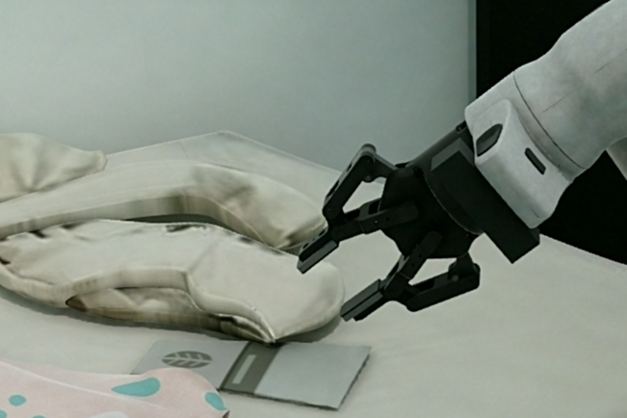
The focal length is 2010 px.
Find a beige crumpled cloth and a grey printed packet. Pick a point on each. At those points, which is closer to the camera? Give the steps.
Beige crumpled cloth: at (3, 183), depth ≈ 223.7 cm
Grey printed packet: at (253, 362), depth ≈ 187.9 cm
Comparison: 187.9 < 223.7
Answer: grey printed packet
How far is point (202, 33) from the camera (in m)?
2.572
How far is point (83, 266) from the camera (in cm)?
200.1
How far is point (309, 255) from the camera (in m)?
1.503
